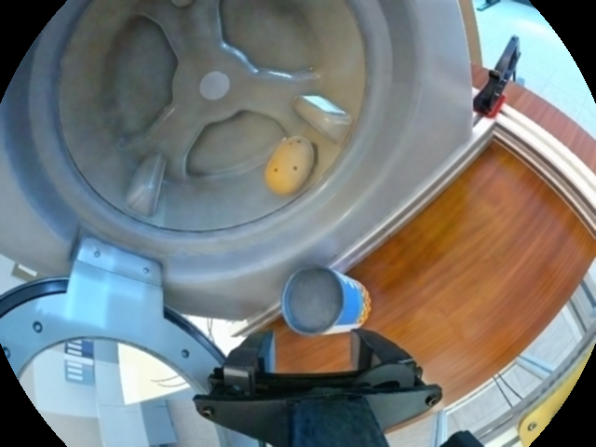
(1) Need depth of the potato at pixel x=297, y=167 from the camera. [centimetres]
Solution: Approximately 18.9cm.
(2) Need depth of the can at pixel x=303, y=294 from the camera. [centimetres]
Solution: Approximately 20.4cm.
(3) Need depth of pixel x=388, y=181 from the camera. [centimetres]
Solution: Approximately 18.0cm.
